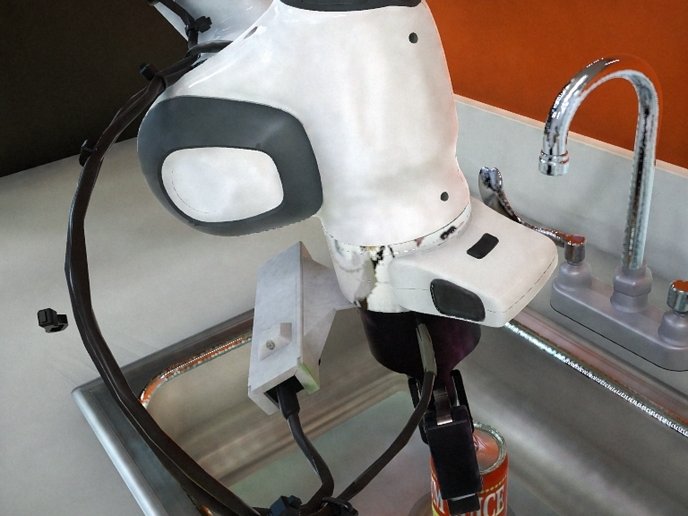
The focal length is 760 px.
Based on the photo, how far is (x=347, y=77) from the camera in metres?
0.36

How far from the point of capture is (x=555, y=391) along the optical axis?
63.7 centimetres

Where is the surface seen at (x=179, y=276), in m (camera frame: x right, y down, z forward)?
(-0.168, 0.019, 0.776)

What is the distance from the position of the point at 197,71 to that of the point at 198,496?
229 mm

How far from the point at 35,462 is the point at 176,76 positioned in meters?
0.32

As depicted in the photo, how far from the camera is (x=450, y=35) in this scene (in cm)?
84.0

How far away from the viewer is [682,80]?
628mm

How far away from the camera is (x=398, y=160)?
1.256ft

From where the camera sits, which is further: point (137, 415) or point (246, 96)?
point (246, 96)

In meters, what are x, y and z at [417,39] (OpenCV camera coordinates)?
(0.035, -0.106, 0.367)

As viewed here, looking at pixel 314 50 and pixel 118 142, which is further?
pixel 118 142

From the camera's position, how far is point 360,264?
42.4 centimetres

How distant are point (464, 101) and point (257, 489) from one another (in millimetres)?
466

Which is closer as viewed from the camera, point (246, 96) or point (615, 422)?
point (246, 96)

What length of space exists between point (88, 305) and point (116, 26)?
2.864 ft

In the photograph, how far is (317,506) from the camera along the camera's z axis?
33.0 cm

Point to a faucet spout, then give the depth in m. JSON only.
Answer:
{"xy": [649, 127], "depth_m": 0.545}

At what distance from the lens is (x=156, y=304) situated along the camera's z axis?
0.73 m
